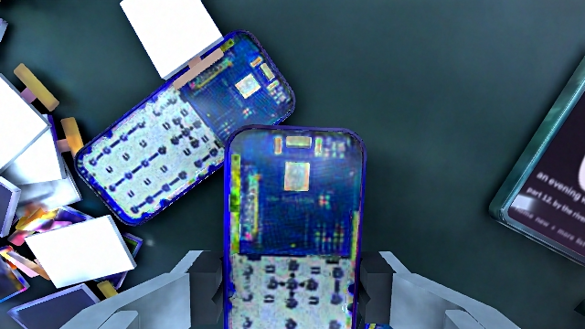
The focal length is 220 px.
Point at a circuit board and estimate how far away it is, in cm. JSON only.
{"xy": [160, 173], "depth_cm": 11.3}
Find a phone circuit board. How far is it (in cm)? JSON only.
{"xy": [292, 174], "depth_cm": 7.4}
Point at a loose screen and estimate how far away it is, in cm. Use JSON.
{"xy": [98, 243], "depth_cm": 11.8}
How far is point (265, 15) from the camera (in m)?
0.113
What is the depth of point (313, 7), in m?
0.113
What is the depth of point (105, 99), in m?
0.116
